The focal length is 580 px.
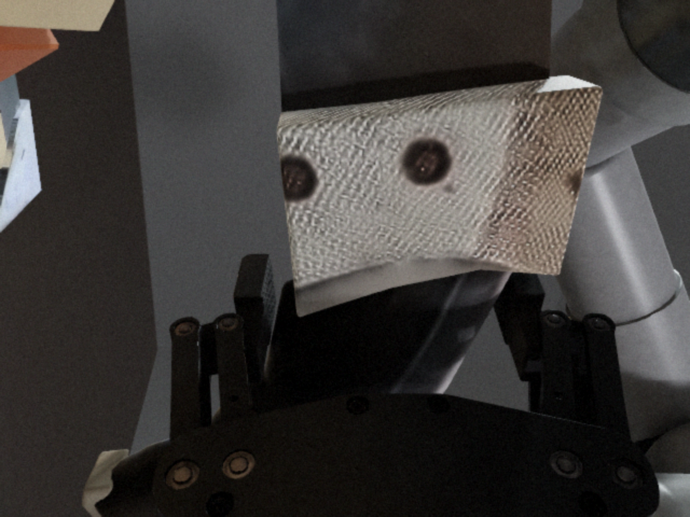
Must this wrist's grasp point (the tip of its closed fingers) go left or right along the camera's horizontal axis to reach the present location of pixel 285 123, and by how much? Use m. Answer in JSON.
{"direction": "left", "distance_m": 0.025}

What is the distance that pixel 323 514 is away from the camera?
98mm

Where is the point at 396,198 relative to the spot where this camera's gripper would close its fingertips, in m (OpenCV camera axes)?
(0.000, -0.021, -0.032)

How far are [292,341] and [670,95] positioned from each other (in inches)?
9.46

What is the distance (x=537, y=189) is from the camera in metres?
0.132

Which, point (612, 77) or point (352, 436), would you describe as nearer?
point (352, 436)

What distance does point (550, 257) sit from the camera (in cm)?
13.9

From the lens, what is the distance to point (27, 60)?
14.1 centimetres

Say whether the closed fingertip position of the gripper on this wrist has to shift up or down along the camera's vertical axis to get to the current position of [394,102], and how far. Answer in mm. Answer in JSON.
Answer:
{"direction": "up", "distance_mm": 44}

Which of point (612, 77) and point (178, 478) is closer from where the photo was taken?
point (178, 478)

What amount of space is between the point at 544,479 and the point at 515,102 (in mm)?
76

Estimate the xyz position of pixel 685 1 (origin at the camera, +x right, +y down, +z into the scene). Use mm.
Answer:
(142, -107, 240)

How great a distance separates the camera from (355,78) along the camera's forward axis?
0.137 metres

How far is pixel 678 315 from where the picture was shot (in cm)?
43.5

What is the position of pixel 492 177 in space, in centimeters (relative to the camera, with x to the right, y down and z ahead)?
(3.3, -1.8, 13.0)

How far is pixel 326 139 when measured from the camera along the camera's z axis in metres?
0.126

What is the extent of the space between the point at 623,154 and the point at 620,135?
85 mm

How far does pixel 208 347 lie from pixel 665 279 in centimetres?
39.8

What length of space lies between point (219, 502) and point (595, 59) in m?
0.286

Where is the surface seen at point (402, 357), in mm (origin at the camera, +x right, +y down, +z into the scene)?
(15, 26, 149)

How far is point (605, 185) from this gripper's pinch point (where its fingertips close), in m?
0.293

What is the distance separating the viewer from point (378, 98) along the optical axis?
0.455ft

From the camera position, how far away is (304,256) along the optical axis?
0.450 ft

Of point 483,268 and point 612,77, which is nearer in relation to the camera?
point 483,268

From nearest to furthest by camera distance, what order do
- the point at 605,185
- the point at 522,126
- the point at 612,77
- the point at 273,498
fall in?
the point at 273,498 < the point at 522,126 < the point at 612,77 < the point at 605,185

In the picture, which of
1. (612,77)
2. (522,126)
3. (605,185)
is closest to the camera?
(522,126)

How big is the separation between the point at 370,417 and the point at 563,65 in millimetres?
274
